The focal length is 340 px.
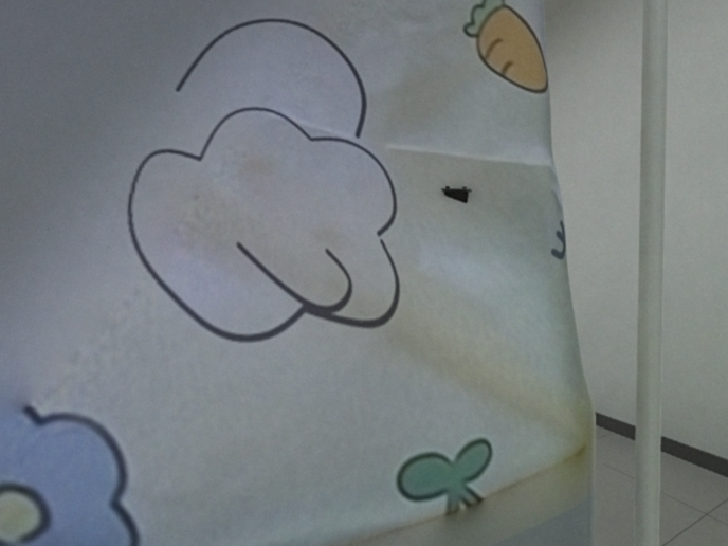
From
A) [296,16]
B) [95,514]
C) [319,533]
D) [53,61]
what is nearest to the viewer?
[95,514]

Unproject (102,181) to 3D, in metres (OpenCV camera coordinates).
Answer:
(-0.140, -0.049, 0.227)

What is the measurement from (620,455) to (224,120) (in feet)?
7.026

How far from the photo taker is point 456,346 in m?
0.261

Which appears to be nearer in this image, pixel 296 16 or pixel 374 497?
pixel 374 497

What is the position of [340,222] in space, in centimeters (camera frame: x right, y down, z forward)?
(-1.1, -3.6, 26.8)

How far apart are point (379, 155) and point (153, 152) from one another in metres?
0.155

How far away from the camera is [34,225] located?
0.214 m

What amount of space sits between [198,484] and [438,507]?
16.0 centimetres

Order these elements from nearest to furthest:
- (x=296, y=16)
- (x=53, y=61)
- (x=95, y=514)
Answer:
1. (x=95, y=514)
2. (x=53, y=61)
3. (x=296, y=16)

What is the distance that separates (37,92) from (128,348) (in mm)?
152

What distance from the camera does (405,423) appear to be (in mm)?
233

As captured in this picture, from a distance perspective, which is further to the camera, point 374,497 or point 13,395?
point 374,497

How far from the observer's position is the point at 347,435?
0.220 metres

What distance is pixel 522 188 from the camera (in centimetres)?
30.9

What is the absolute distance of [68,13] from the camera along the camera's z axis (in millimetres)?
248

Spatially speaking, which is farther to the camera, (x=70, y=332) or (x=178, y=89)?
(x=178, y=89)

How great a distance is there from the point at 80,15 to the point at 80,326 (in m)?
0.189

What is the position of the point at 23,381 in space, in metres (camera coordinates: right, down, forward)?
(-0.158, 0.055, 0.196)

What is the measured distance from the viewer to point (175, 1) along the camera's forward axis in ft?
0.883

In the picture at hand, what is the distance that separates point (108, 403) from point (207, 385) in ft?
0.145

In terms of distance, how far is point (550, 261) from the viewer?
11.93 inches

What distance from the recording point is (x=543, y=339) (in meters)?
0.286
